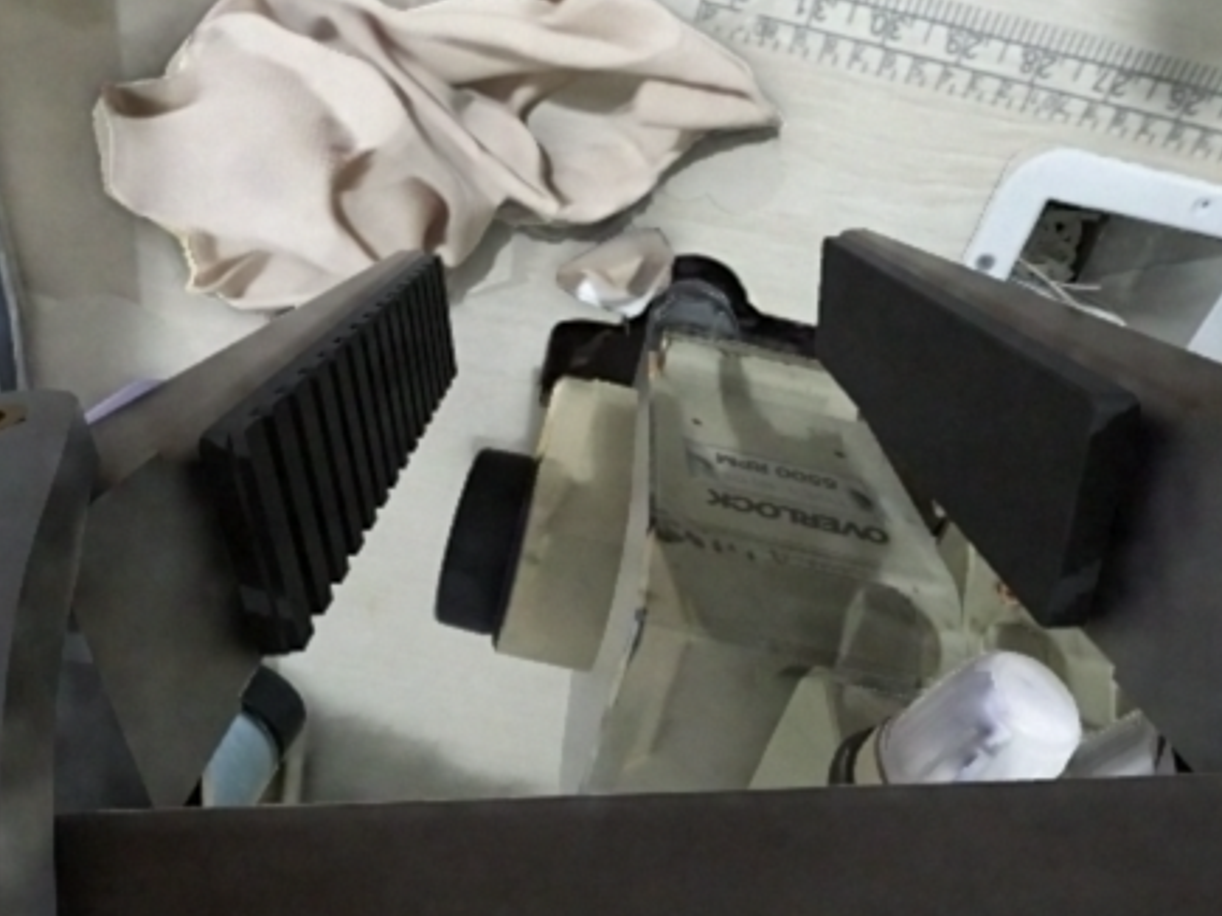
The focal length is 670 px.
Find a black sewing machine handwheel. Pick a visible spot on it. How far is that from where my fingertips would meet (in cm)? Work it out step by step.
Where the fingertips would meet: at (633, 293), depth ≈ 11.4 cm
Black sewing machine handwheel: at (495, 507), depth ≈ 20.7 cm
Ahead = object depth − fingertip depth = 20.7 − 11.4 = 9.3 cm
Right of the fingertips ≈ -3.8 cm
Down from the fingertips ≈ 5.6 cm
Distance = √(ahead² + right² + down²) = √(9.3² + (-3.8)² + 5.6²) = 11.5 cm
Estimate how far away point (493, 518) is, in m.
0.205
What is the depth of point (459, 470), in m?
0.298
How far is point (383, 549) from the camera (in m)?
0.320
